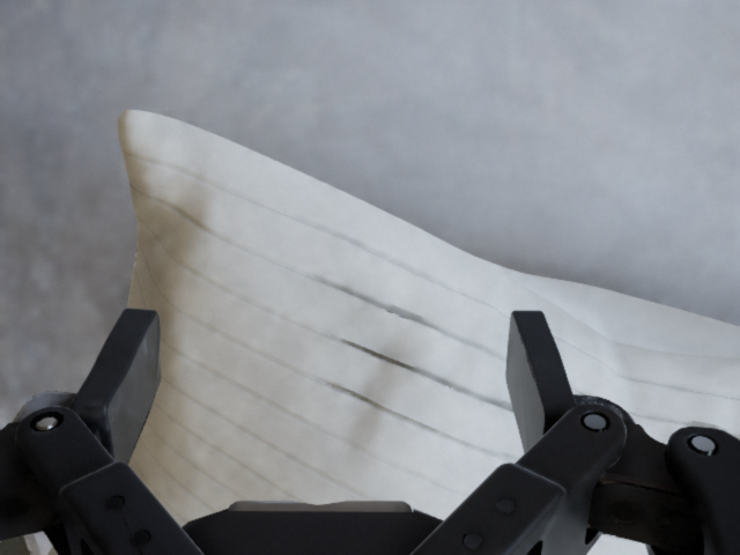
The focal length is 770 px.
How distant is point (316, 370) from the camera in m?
0.210

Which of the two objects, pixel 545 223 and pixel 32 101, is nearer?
pixel 32 101

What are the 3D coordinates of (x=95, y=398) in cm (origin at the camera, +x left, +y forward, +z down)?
(5.4, 15.2, 2.4)

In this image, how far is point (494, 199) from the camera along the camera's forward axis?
0.329 metres

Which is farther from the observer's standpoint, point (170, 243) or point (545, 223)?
point (545, 223)

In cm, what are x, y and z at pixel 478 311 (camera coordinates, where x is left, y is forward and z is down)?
(-3.2, 22.6, 1.0)

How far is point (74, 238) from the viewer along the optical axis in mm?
341

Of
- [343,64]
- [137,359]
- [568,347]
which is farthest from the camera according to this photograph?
[343,64]

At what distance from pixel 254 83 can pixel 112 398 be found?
17.7cm

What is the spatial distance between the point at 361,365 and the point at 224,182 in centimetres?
6.2

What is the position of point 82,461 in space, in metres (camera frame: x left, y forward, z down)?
(0.049, 0.132, 0.032)

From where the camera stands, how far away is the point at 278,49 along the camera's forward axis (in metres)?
0.293

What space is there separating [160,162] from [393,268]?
0.071 m

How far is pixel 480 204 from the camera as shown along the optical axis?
0.329 meters

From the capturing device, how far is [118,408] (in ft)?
0.518

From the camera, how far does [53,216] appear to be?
13.26 inches

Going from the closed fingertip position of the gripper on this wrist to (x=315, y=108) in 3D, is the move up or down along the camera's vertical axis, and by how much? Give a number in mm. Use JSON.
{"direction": "up", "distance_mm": 76}

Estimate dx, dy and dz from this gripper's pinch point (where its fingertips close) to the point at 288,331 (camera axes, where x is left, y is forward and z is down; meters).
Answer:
(0.014, 0.012, 0.006)

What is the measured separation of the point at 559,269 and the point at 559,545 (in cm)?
23.1

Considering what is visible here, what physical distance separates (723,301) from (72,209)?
30.2cm

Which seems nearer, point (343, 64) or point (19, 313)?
point (343, 64)

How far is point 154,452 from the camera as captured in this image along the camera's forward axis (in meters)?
0.251

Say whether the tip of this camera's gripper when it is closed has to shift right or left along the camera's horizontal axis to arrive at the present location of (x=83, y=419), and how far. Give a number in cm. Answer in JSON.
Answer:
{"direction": "left", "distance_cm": 4.8}

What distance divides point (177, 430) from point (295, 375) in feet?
0.165

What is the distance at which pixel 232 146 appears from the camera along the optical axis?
0.211 meters

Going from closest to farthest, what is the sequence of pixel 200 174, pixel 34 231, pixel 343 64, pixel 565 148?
1. pixel 200 174
2. pixel 343 64
3. pixel 565 148
4. pixel 34 231

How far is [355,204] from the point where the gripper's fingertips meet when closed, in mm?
38
